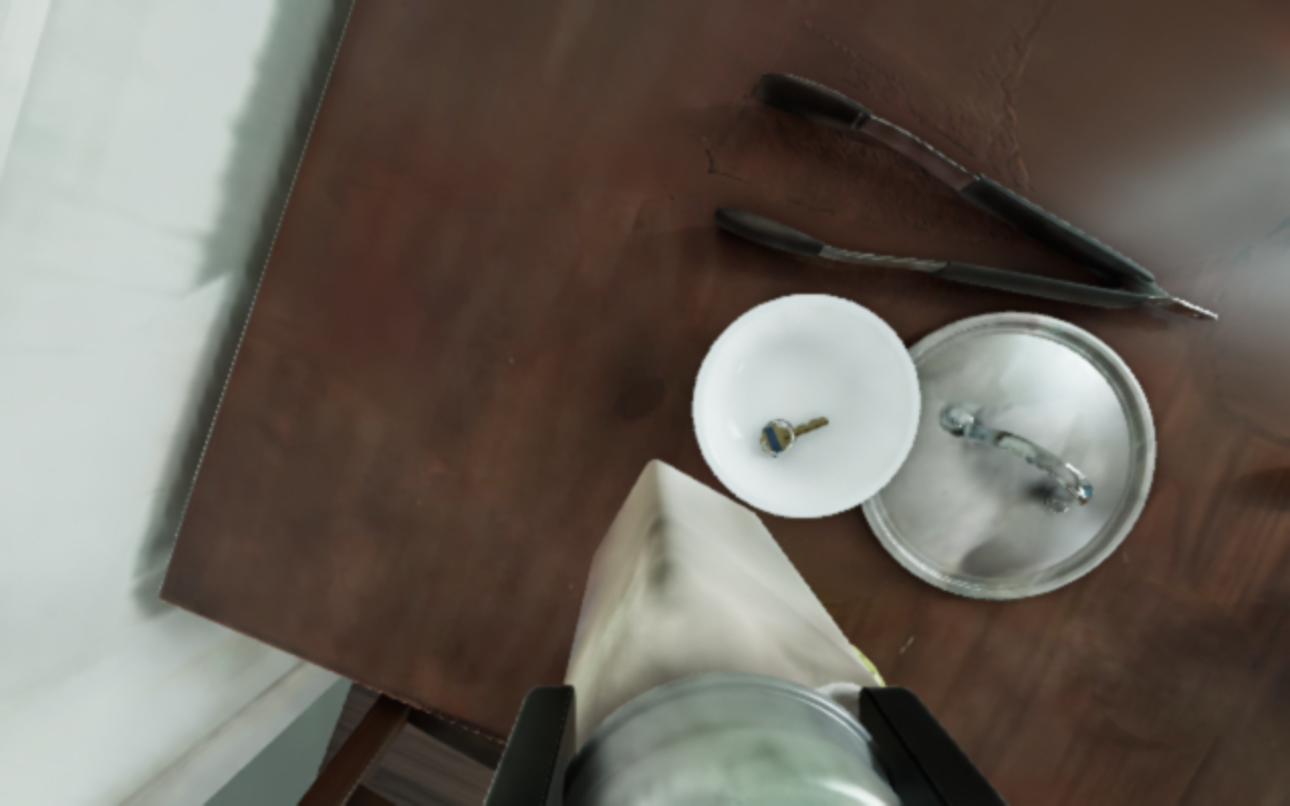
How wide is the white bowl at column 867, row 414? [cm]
It's about 13.5 cm across.
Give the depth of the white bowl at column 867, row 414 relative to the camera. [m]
Depth: 0.293 m.
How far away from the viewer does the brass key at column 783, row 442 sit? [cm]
30.1 cm or so.
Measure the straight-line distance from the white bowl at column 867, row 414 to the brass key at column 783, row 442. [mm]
~57 mm
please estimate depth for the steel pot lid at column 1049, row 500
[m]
About 0.290 m from the camera.
